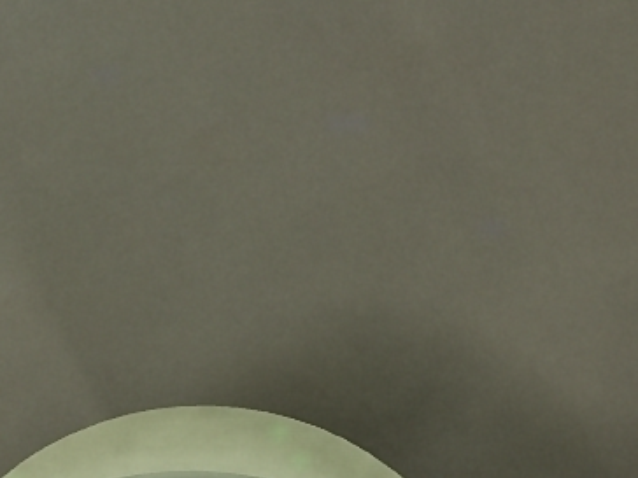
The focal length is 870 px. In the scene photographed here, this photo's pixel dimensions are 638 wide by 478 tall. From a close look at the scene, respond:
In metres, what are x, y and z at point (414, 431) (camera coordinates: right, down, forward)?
(0.016, 0.031, 0.150)

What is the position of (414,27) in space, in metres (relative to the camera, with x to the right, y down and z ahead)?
(0.014, -0.032, 0.126)

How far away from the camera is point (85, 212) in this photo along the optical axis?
0.136 meters

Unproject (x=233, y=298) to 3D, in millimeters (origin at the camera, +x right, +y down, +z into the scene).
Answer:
(-14, 9, 141)

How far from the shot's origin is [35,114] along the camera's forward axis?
5.12 inches

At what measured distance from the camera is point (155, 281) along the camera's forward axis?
0.460ft

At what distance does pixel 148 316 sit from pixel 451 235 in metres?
0.050

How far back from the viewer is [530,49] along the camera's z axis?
127mm

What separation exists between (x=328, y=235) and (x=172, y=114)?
1.21 inches

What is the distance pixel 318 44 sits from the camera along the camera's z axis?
127 millimetres

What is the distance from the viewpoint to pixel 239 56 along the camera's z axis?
0.417 ft

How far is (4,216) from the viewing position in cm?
13.6

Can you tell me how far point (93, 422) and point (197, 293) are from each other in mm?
30

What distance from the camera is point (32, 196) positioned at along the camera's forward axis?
13.5cm

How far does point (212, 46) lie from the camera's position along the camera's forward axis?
127 mm
